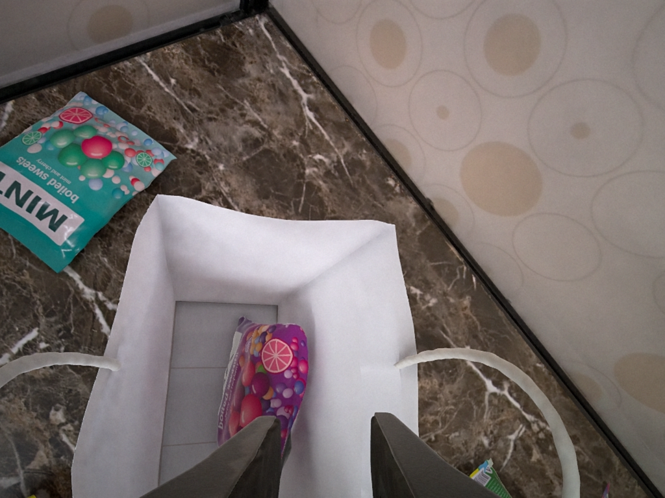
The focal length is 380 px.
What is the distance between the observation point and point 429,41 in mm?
447

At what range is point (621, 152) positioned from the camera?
37.3cm

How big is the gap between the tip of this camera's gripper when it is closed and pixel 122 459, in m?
0.154

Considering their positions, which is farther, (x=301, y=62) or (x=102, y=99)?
(x=301, y=62)

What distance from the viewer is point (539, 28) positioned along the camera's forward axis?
0.362 m

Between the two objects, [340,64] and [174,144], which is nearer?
[174,144]

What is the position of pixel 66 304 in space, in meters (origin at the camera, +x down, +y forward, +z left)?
(0.053, 0.366, 0.256)

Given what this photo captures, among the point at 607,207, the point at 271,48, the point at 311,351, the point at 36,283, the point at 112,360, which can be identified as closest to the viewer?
the point at 112,360

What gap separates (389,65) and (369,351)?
420 millimetres

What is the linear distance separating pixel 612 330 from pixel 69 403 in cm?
62.1

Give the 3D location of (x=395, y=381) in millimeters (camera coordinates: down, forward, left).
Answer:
(66, 190, -32)

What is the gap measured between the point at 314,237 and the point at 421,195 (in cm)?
41.1

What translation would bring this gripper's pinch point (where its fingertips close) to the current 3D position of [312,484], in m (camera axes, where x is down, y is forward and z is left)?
(0.122, 0.183, 0.013)

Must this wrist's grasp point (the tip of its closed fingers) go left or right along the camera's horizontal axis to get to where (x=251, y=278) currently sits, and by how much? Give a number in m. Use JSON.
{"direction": "left", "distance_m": 0.064}

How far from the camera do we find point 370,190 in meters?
0.528

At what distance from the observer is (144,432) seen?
25.6 centimetres

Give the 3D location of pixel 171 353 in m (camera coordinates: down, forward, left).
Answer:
(0.105, 0.384, 0.162)

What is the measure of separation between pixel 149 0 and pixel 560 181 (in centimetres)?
55.4

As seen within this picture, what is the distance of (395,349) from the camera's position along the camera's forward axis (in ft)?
0.635

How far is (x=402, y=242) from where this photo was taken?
0.522m

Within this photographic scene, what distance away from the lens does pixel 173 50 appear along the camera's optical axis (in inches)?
19.04

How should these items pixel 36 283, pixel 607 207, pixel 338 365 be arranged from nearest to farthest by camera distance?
pixel 338 365 < pixel 36 283 < pixel 607 207

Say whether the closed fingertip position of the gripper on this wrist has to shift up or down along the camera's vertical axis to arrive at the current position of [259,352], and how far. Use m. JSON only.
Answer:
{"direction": "down", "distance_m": 0.038}

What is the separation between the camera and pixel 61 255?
0.363 m

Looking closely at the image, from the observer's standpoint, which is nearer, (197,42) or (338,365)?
(338,365)

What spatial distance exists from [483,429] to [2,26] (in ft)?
2.341

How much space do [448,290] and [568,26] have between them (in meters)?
0.321
